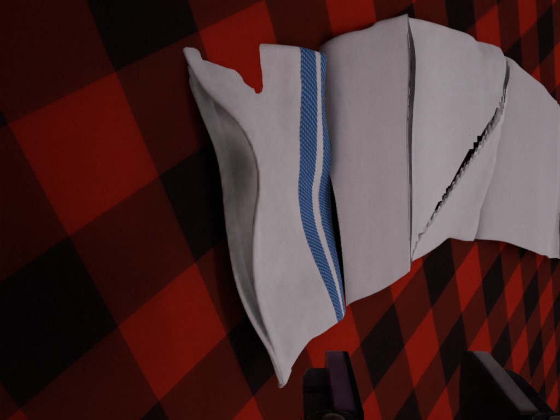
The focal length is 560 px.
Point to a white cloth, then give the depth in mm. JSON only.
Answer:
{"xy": [283, 153], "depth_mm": 261}

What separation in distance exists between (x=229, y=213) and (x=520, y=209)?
315 millimetres

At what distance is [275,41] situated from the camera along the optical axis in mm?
248

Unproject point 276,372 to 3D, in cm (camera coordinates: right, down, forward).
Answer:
(-0.1, 7.1, 24.7)

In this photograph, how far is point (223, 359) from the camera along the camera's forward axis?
25.0cm

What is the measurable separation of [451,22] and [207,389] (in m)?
0.278

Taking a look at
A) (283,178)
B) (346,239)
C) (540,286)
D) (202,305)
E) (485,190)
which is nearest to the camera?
(202,305)

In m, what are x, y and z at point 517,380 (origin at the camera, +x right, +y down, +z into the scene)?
(0.062, 0.045, 0.147)

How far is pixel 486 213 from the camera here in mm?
439

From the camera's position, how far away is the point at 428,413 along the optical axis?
0.420m

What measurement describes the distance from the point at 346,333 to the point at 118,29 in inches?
8.20

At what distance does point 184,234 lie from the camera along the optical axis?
0.224 m

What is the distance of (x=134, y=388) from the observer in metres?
0.216

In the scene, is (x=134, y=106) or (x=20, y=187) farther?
(x=134, y=106)

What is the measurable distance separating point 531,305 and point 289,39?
0.447 meters

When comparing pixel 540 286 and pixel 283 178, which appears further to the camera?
pixel 540 286

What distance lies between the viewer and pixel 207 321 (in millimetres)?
240

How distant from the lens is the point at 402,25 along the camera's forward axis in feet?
1.029
